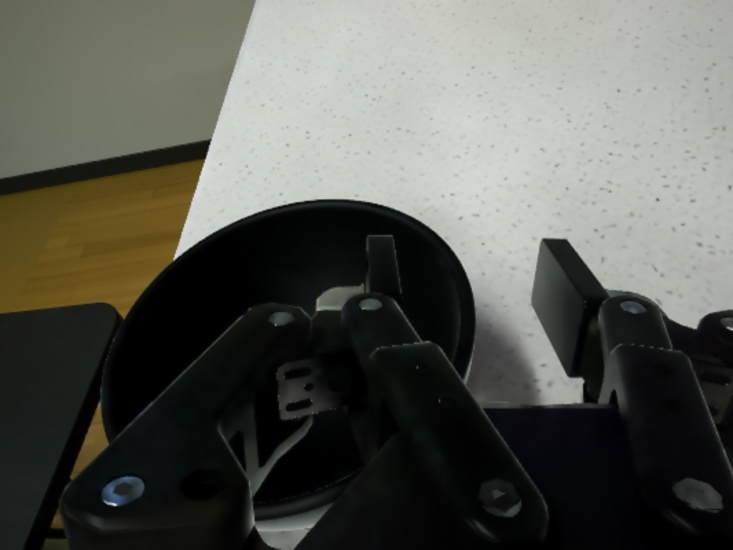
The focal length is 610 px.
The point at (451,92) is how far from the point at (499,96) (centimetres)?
Around 3.1 centimetres.
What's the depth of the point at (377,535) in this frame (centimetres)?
Around 7.7 centimetres.
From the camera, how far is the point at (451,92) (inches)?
Around 14.7 inches.
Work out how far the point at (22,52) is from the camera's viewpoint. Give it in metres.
Around 1.758 metres.
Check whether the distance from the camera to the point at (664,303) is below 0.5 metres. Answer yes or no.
Yes.
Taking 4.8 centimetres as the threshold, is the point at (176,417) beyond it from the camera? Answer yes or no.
Yes.
